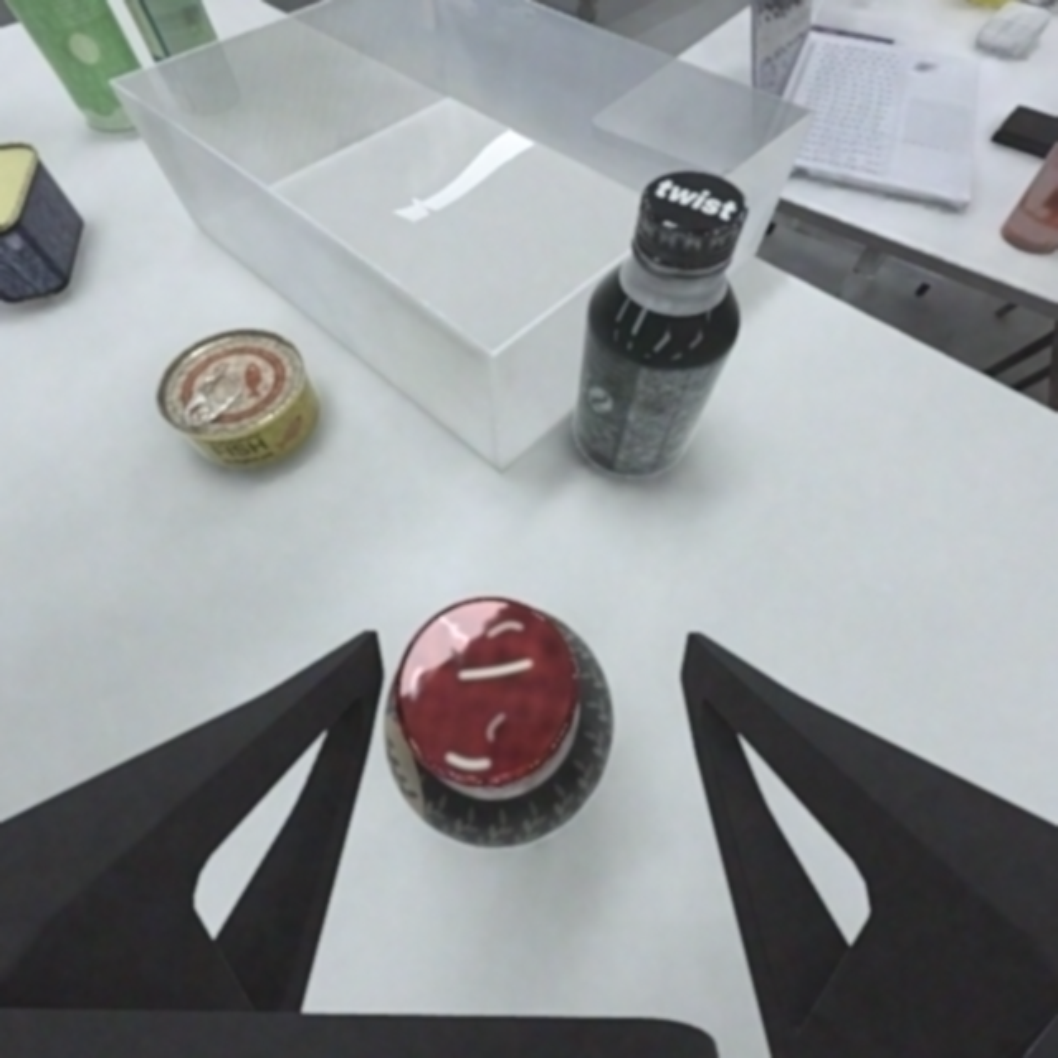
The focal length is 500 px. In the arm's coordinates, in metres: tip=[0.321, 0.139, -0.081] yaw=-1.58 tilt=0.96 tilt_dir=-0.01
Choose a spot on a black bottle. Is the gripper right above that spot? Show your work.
Black bottle: pixel (638, 318)
Going straight down, the gripper lands at: (532, 666)
Offset right in the picture: about 0.041 m
Offset up in the picture: about 0.133 m
Picture right, in the arm's axes = (cos(yaw), sin(yaw)) = (cos(-1.58), sin(-1.58)) = (-0.009, -1.000)
Picture up, in the arm's axes = (-sin(yaw), cos(yaw)) = (1.000, -0.009)
Move = offset right * picture right + offset up * picture up = 0.041 * (-0.009, -1.000) + 0.133 * (1.000, -0.009) = (0.133, -0.042) m
New position = tip + move = (0.321, 0.139) + (0.133, -0.042) = (0.454, 0.097) m
Distance to move = sqrt(0.133^2 + (-0.042)^2) = 0.139 m
Lined up (within 0.02 m)? 0.139 >= 0.02, so no
